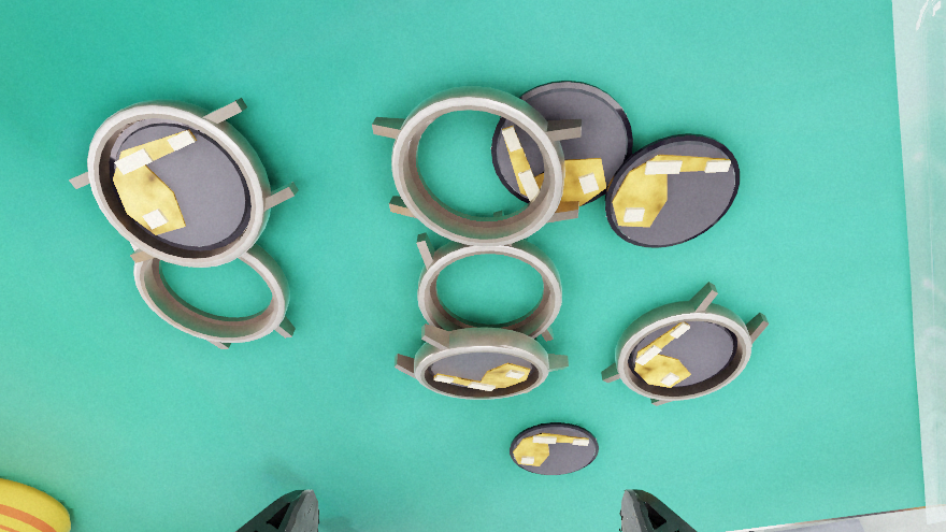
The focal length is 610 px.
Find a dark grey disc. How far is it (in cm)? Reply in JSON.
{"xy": [567, 457], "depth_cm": 25.3}
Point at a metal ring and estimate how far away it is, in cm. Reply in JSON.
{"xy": [162, 297], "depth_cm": 19.4}
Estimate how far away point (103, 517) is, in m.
0.297
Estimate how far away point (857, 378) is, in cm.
22.4
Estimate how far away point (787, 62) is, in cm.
14.6
